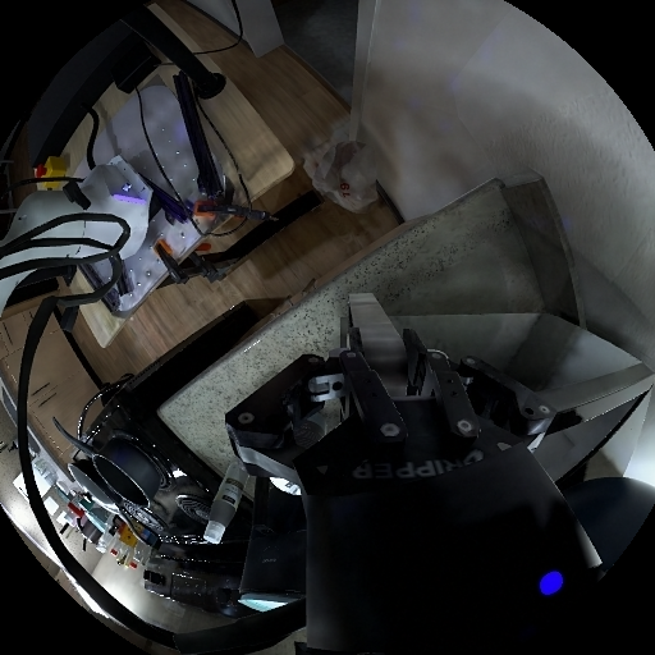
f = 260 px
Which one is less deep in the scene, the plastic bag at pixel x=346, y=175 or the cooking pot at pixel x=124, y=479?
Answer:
The cooking pot.
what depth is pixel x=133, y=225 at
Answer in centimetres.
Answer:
33.0 cm.
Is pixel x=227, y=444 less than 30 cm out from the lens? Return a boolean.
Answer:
False
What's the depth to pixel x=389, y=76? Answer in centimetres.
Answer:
33.6 cm.
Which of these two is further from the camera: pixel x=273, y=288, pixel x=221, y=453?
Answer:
Pixel x=273, y=288.
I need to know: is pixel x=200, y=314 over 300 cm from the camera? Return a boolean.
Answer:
False
